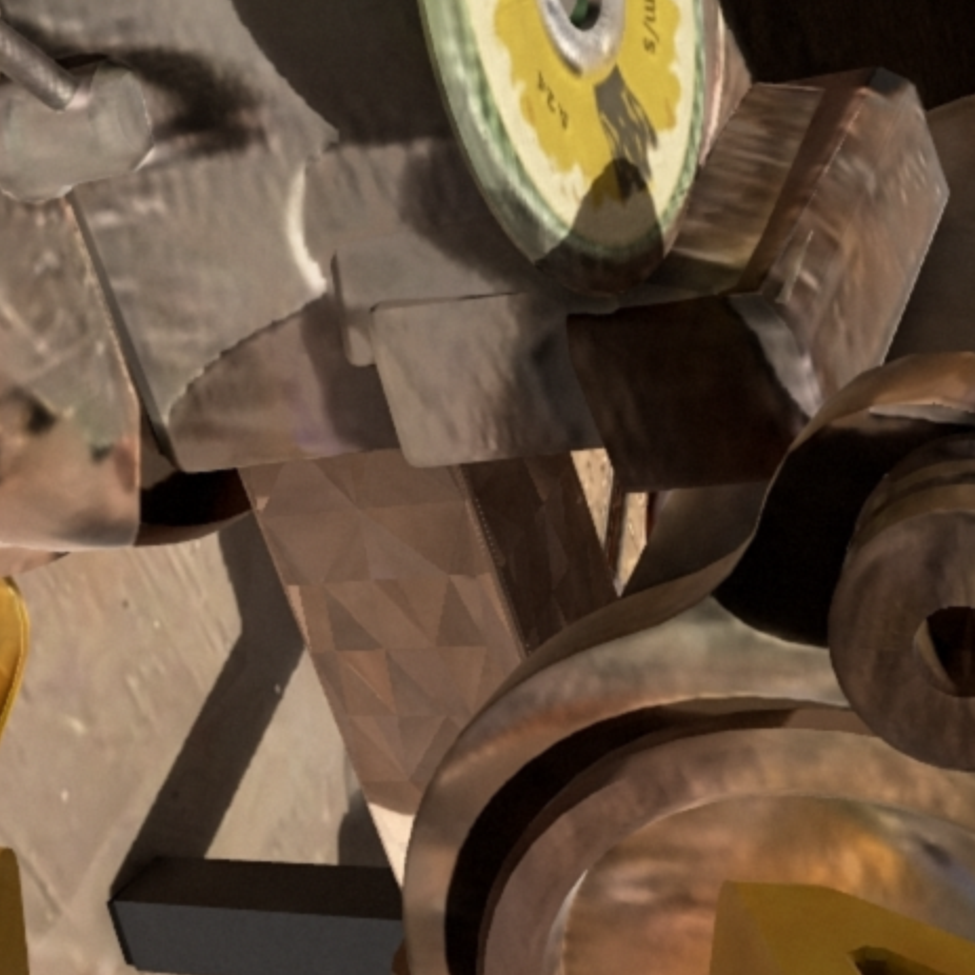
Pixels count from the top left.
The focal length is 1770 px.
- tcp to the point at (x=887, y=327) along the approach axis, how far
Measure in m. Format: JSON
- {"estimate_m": 0.171}
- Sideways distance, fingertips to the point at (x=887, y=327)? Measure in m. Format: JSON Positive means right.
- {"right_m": 0.077}
